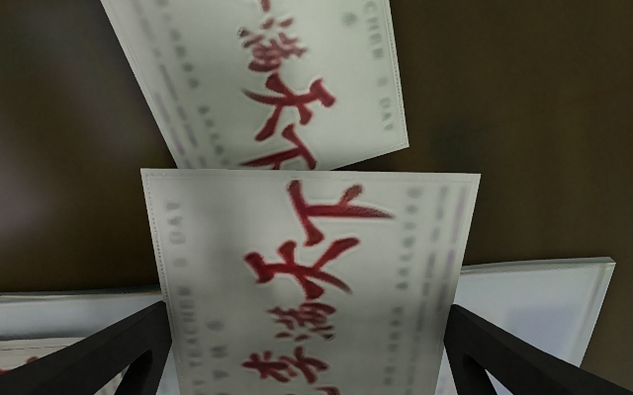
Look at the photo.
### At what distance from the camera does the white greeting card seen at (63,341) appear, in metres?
0.144 m.

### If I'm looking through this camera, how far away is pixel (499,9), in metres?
0.130 m.

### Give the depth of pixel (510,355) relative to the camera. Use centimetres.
7.7 cm.

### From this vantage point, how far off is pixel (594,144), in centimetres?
15.8 cm.

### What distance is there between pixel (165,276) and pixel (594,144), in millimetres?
187 mm.

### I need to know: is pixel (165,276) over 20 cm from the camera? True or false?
False.

